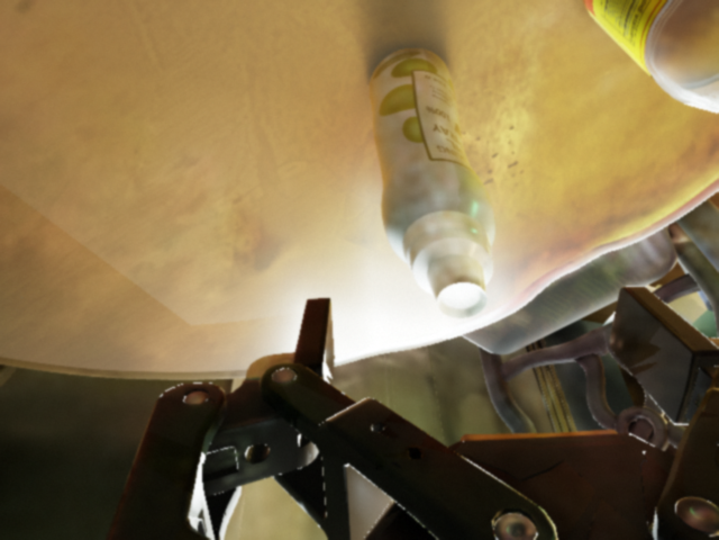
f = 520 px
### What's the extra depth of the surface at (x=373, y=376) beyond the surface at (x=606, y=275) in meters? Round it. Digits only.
0.45

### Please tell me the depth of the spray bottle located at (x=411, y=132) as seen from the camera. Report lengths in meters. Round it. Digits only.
0.26

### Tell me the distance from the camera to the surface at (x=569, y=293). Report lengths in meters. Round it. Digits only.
0.89

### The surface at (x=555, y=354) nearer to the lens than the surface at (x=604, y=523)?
no

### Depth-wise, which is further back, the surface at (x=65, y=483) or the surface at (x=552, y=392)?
surface at (x=552, y=392)

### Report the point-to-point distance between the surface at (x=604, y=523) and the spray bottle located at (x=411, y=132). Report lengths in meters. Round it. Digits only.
0.21

